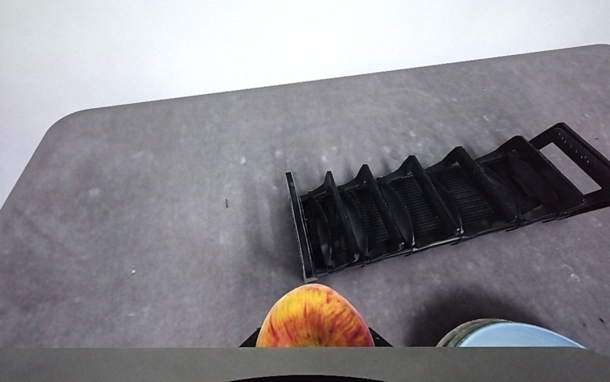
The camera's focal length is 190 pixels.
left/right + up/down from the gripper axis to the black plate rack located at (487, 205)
right: 26.3 centimeters, up: 7.6 centimeters
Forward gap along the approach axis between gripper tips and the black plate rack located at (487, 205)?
about 15.4 centimeters
